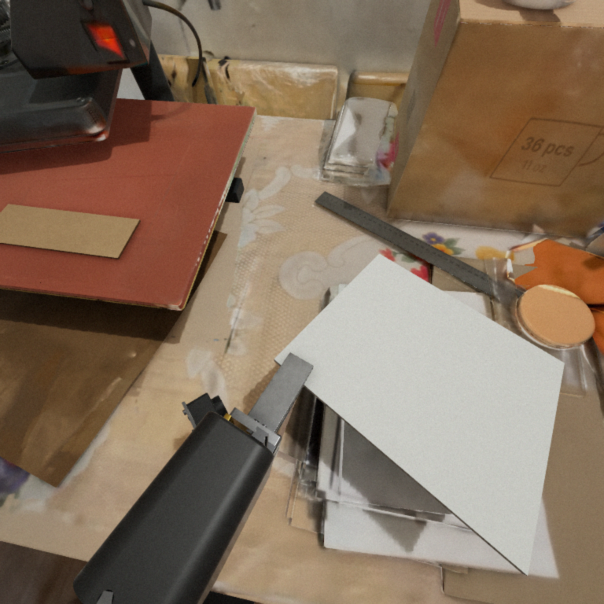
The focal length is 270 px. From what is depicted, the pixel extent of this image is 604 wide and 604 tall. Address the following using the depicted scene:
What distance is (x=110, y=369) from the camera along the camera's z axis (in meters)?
0.360

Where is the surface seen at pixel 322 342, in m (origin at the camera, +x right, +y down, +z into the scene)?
(0.019, 0.038, 0.248)

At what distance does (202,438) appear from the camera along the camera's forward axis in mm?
129

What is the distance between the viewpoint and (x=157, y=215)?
1.165 ft

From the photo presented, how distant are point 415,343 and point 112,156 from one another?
19.87 inches

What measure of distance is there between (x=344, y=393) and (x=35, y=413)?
0.398 m

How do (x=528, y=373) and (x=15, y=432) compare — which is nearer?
(x=528, y=373)

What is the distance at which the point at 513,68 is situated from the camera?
0.913 feet

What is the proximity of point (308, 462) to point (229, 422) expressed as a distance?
19.4 centimetres

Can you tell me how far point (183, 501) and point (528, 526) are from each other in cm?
22.6

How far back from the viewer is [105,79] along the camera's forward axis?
1.290 ft

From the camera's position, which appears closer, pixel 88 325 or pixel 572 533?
pixel 572 533

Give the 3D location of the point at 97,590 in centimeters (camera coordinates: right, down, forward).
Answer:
(-7.3, 10.3, 9.6)

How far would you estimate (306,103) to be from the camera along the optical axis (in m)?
0.651

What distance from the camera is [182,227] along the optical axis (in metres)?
0.345

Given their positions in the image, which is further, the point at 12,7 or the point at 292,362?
the point at 12,7

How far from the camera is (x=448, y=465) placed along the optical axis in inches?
7.83
